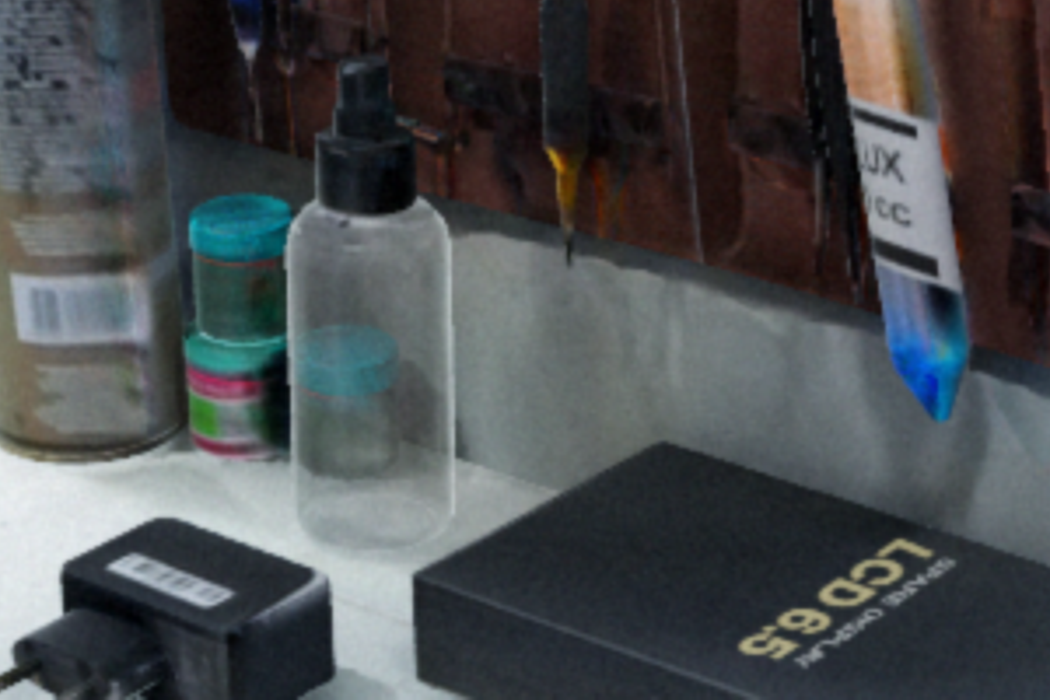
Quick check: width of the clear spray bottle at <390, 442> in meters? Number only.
0.039
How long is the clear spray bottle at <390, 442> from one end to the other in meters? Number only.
0.085
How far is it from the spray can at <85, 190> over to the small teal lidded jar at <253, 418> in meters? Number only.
0.075
